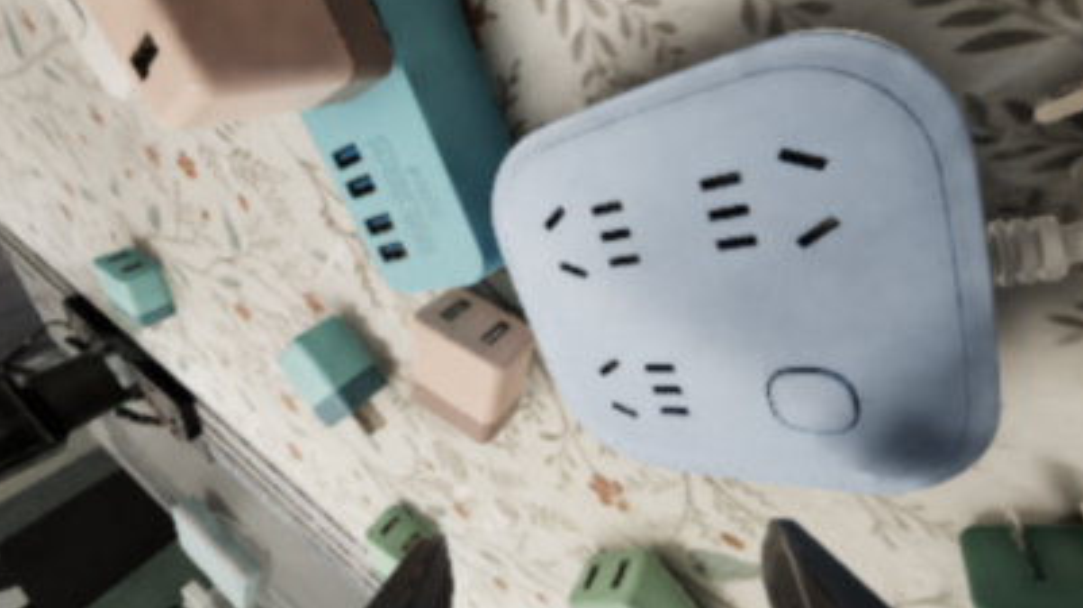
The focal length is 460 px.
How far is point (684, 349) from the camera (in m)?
0.108
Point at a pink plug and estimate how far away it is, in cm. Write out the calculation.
Pixel: (465, 390)
Opposite edges: (413, 334), (521, 394)
Apparent size = √((521 − 413)² + (394 − 334)²) = 124 px
Actual size ≈ 4.6 cm
Distance from the camera = focal length × actual size / apparent size = 460 × 4.6 / 124 = 17.1 cm
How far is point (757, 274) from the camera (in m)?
0.092
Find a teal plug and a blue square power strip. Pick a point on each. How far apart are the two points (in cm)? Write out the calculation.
Teal plug: at (344, 390), depth ≈ 22.3 cm
Blue square power strip: at (835, 182), depth ≈ 7.9 cm
Offset in the image plane ≈ 16.8 cm
Depth offset = 22.3 − 7.9 = 14.4 cm
Total distance = √(offset in the image plane² + depth offset²) = √(16.8² + 14.4²) = 22.1 cm
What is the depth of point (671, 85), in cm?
8.6
